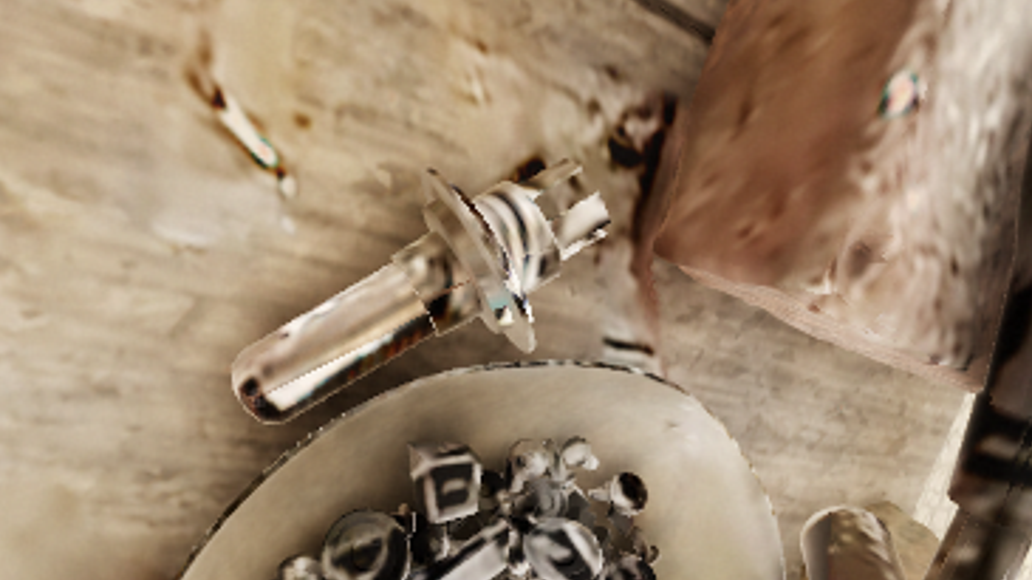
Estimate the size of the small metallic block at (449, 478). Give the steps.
Actual size ≈ 1.6 cm
Edges: (413, 483), (480, 475)
Apparent size = √((480 - 413)² + (483 - 475)²) = 67 px
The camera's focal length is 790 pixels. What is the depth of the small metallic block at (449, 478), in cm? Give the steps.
Depth = focal length × actual size / apparent size = 790 × 1.6 / 67 = 18.9 cm
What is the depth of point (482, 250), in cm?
14.1
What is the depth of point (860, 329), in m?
0.171
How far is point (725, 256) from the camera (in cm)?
17.5
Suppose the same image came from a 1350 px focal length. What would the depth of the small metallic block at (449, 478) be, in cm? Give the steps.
Depth = focal length × actual size / apparent size = 1350 × 1.6 / 67 = 32.2 cm
